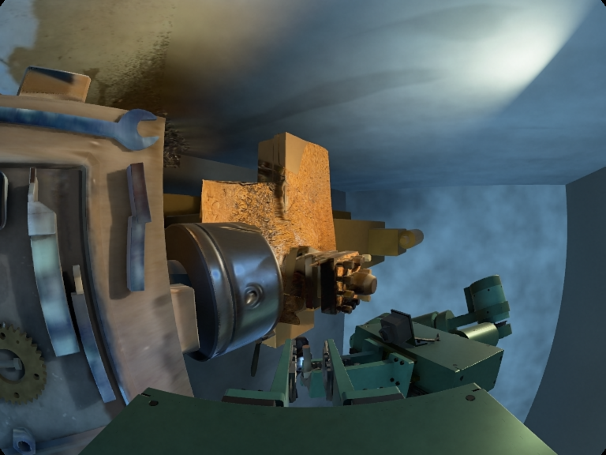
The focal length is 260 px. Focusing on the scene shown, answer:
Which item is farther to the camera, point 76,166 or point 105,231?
point 105,231

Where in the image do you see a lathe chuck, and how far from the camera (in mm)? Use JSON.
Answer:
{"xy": [242, 265], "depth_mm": 367}

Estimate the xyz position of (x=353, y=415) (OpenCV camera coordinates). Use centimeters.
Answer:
(1.9, 7.1, 7.8)

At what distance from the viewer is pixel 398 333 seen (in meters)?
0.20

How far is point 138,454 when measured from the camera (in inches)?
1.81

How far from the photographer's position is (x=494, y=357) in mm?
170

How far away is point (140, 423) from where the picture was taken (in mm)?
61

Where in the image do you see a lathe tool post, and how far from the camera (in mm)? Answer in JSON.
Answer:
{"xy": [327, 276], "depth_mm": 676}

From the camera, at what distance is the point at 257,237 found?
0.43 meters

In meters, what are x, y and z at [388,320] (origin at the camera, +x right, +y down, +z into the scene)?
(0.078, 0.085, 0.217)

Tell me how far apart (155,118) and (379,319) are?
54.7 cm

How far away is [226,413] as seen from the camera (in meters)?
0.08

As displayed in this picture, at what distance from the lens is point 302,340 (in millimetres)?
929

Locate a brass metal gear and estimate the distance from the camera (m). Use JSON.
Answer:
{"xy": [38, 352], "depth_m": 0.116}

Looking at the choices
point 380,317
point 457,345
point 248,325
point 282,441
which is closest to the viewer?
point 282,441

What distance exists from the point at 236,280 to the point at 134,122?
24.0 centimetres

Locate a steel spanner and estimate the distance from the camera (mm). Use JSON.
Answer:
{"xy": [129, 135], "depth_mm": 195}

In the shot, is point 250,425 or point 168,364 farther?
point 168,364

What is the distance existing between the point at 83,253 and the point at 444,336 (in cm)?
36.7

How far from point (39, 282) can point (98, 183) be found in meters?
0.10

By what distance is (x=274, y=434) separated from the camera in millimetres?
68
